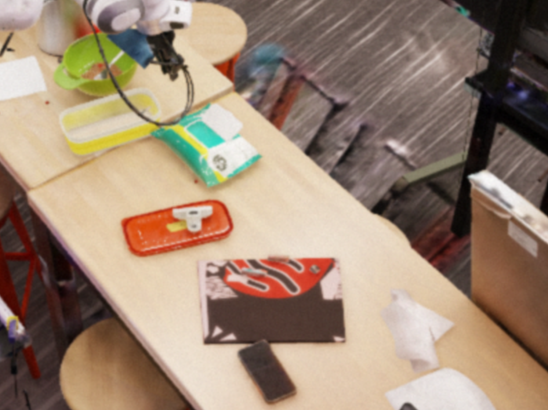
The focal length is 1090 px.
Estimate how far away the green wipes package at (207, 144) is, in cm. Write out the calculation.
True size ≈ 16.0 cm
Endpoints: (182, 160), (241, 124)
Apparent size = √((241 - 182)² + (160 - 124)²) = 69 px
Distance = focal length · true size / apparent size = 1090 · 16.0 / 69 = 252.8 cm
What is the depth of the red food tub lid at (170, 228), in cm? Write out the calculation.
True size ≈ 24.3 cm
Endpoints: (124, 239), (230, 216)
Apparent size = √((230 - 124)² + (239 - 216)²) = 108 px
Distance = focal length · true size / apparent size = 1090 · 24.3 / 108 = 245.2 cm
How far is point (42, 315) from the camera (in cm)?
349.3
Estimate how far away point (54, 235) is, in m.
2.484
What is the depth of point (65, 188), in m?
2.533
